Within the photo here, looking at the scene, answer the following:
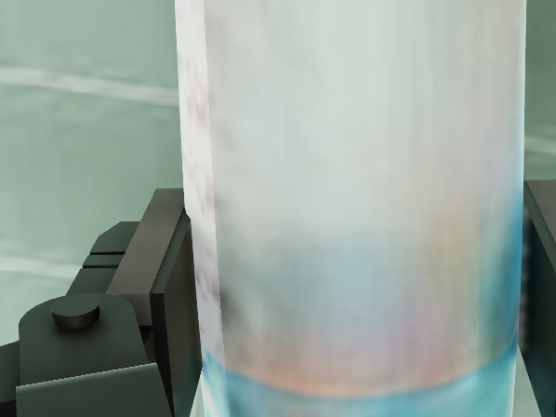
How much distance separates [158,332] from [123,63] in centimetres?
8.6

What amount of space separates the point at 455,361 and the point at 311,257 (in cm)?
2.4

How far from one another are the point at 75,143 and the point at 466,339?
0.320 feet

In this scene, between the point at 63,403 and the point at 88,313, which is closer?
the point at 63,403

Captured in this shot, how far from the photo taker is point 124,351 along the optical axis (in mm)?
108

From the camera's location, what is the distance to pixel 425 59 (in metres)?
0.119

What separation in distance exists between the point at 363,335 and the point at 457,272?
0.014 meters

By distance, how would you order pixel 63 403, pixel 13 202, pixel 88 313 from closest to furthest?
1. pixel 63 403
2. pixel 88 313
3. pixel 13 202

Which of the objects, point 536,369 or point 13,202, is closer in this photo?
point 536,369

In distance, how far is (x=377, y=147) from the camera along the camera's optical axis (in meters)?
0.121

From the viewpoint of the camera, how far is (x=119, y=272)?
12.8 centimetres

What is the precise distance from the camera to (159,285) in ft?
0.407

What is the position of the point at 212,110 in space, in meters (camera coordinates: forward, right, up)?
(0.128, -0.008, 0.012)

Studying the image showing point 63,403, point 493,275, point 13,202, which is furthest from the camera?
point 13,202

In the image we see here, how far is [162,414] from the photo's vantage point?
88 millimetres

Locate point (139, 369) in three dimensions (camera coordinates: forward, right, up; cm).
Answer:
(9.5, -1.2, -1.4)

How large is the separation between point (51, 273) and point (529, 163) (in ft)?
0.312

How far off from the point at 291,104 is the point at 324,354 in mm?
31

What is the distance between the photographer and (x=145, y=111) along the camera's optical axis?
20.2 centimetres

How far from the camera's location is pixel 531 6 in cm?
19.1

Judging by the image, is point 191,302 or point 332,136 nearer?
point 332,136

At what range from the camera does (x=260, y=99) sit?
0.404 feet

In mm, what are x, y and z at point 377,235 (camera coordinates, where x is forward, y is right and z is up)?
(125, 12, -3)
